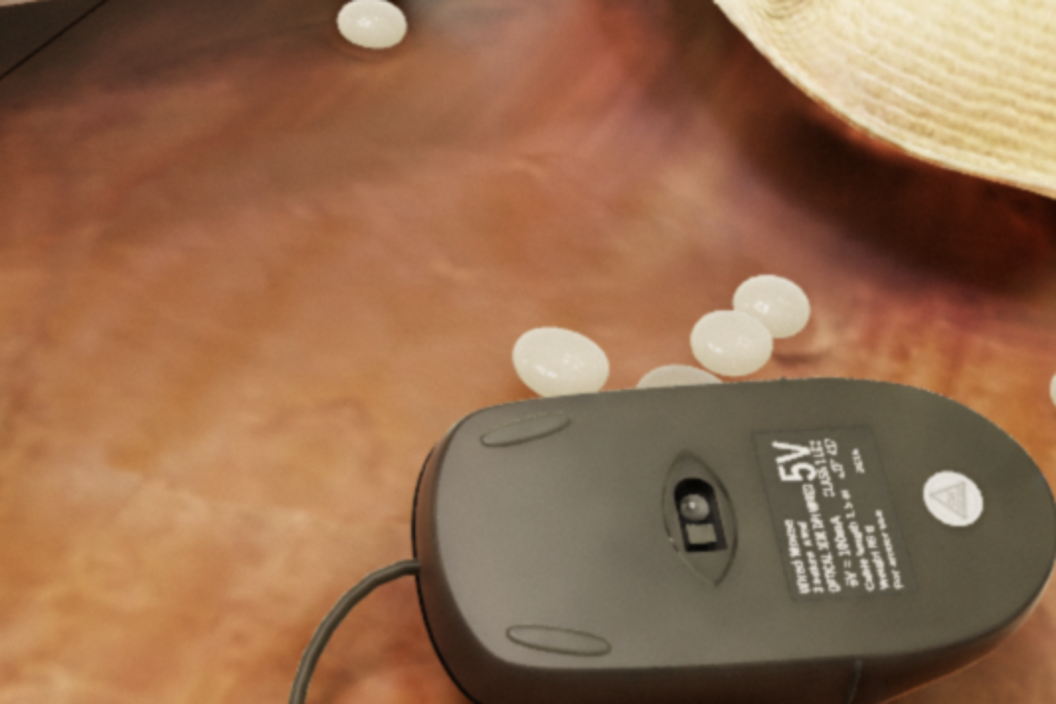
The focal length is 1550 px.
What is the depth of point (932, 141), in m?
0.365
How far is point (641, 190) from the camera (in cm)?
37.2
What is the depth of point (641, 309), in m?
0.337
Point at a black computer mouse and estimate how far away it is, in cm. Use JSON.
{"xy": [562, 608], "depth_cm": 23.7}
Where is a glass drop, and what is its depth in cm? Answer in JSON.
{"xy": [390, 22], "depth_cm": 39.0}
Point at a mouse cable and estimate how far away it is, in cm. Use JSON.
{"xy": [333, 616], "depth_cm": 24.2}
